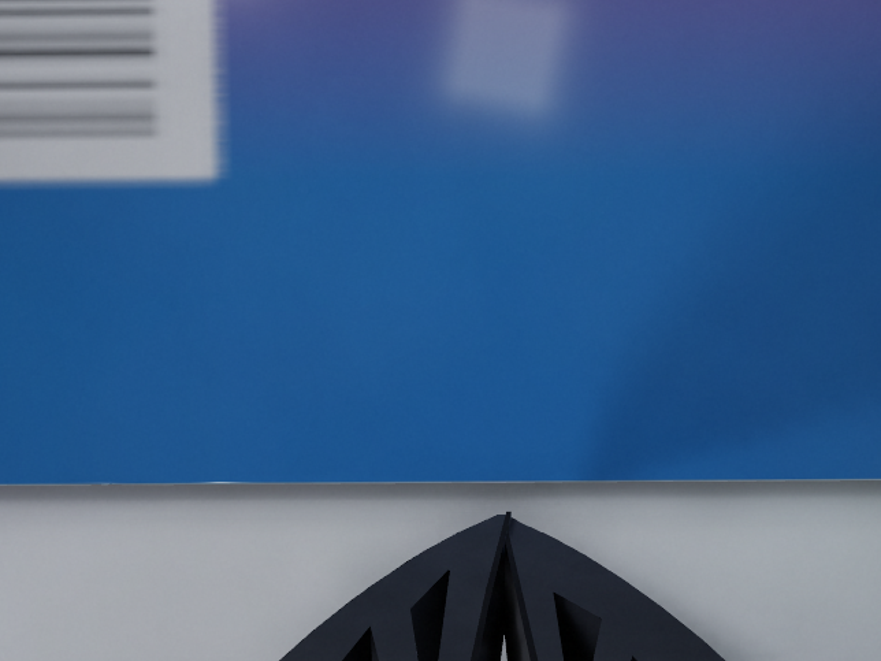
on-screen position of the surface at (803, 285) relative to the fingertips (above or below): Above
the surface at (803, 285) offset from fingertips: Right 4 centimeters, then up 4 centimeters, then forward 2 centimeters
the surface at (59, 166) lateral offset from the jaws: Left 7 centimeters
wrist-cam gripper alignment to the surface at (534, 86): Right 0 centimeters, then up 7 centimeters
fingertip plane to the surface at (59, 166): 2 centimeters
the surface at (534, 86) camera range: 10 centimeters
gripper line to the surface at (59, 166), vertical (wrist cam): Up 6 centimeters
